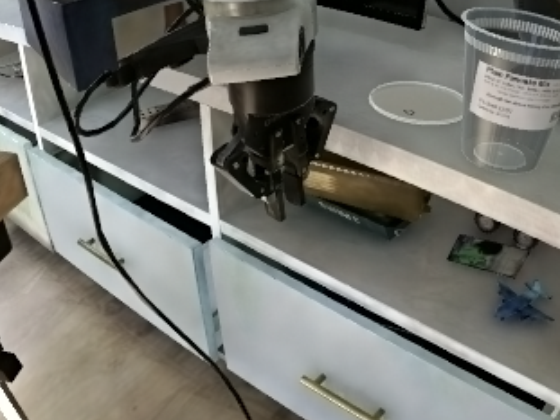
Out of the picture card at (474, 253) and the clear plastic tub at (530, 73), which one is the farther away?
That would be the picture card.
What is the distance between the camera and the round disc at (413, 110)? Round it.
Close to 0.64 m.
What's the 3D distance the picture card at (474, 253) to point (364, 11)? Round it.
Just about 0.38 m.
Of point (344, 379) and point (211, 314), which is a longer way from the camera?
My answer is point (211, 314).
